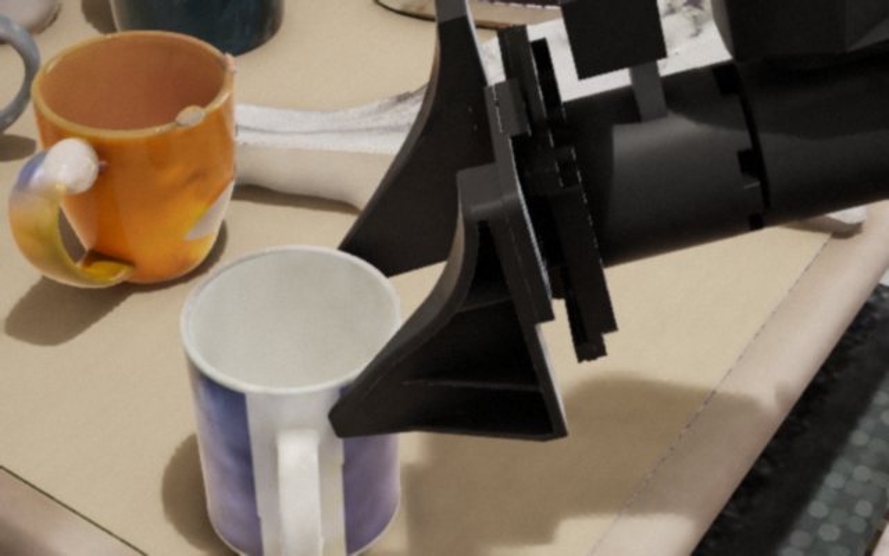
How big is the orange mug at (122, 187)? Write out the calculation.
Real span ≈ 11.3 cm
Edge pixels: (122, 32), (122, 280)
Span in pixels = 280 − 32 = 248 px
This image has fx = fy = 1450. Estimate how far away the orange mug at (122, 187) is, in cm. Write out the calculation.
Distance = focal length × real span / span in pixels = 1450 × 11.3 / 248 = 66.1 cm
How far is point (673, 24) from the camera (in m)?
0.728
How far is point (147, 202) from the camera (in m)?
0.620
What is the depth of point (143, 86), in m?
0.674
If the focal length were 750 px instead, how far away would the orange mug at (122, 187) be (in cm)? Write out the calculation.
Distance = focal length × real span / span in pixels = 750 × 11.3 / 248 = 34.2 cm
